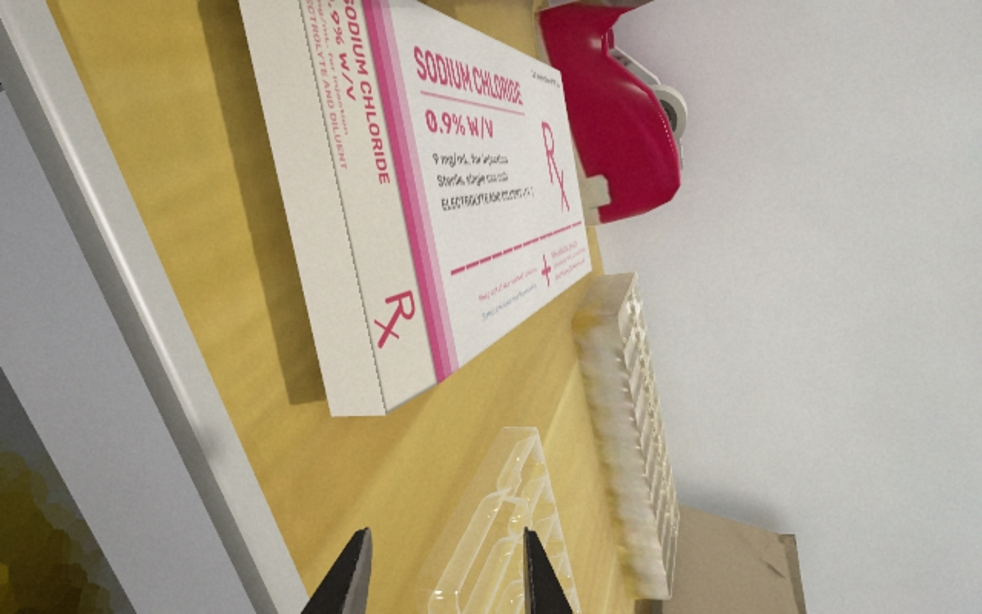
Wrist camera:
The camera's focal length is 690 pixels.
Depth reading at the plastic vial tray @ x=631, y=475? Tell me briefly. Looks like 43.5 centimetres.
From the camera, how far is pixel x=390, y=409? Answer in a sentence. It's about 16.5 centimetres away.
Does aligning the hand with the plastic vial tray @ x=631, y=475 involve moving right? Yes
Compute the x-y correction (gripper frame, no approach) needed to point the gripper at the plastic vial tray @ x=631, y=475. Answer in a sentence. To line the gripper up with the plastic vial tray @ x=631, y=475 in its own frame, it should move 9.5 centimetres to the right and 21.9 centimetres down.
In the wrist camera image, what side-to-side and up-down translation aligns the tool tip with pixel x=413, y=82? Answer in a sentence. I'd say 1.5 centimetres to the left and 4.3 centimetres up.
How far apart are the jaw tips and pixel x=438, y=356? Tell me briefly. approx 8.9 centimetres
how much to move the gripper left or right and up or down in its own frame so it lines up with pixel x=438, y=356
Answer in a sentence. To center pixel x=438, y=356 on the tool axis, the gripper moves 0.8 centimetres to the left and 2.2 centimetres down.
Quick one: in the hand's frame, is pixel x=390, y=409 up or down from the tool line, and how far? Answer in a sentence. The up/down offset of pixel x=390, y=409 from the tool axis, in the gripper's own frame, is 2.3 centimetres down.
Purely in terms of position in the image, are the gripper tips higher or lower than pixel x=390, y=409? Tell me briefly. In the image, the gripper tips appear lower than pixel x=390, y=409.
